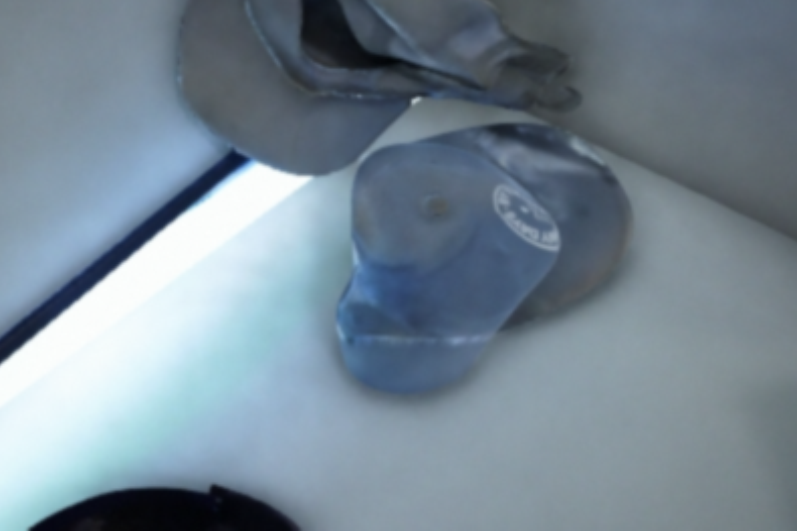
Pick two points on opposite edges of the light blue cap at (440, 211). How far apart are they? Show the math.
True size ~ 14.1 cm
Edges: (395, 143), (516, 324)
Apparent size = sqrt((516 - 395)**2 + (324 - 143)**2) = 218 px
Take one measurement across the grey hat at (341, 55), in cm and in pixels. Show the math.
True size ~ 28.3 cm
Edges: (181, 18), (572, 109)
Apparent size = sqrt((572 - 181)**2 + (109 - 18)**2) = 401 px
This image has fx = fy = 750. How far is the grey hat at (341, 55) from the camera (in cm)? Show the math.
Depth = focal length * true size / apparent size = 750 * 28.3 / 401 = 52.9 cm
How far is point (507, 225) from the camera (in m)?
0.439
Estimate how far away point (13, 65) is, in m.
0.400
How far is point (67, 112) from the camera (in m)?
0.440
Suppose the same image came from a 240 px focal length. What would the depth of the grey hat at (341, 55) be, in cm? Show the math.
Depth = focal length * true size / apparent size = 240 * 28.3 / 401 = 16.9 cm
